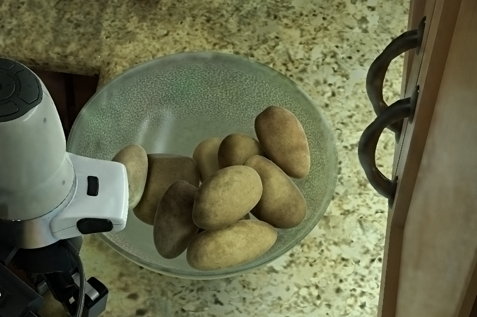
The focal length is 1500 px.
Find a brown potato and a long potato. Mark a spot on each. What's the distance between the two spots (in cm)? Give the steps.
Brown potato: at (227, 239), depth ≈ 156.4 cm
Long potato: at (271, 136), depth ≈ 161.9 cm
Gap in the image plane ≈ 12.4 cm
Depth gap = 161.9 − 156.4 = 5.5 cm
Total distance = √(gap in the image plane² + depth gap²) = √(12.4² + 5.5²) = 13.6 cm
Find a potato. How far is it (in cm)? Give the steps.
Pixel: (212, 209)
Edge pixels: (192, 213), (260, 179)
Size in pixels = √((260 − 192)² + (213 − 179)²) = 76 px
Actual size ≈ 8.4 cm
Depth = focal length × actual size / size in pixels = 1500 × 8.4 / 76 = 165.8 cm
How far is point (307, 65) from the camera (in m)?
1.789
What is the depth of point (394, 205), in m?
1.009
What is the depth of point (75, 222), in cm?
132.2
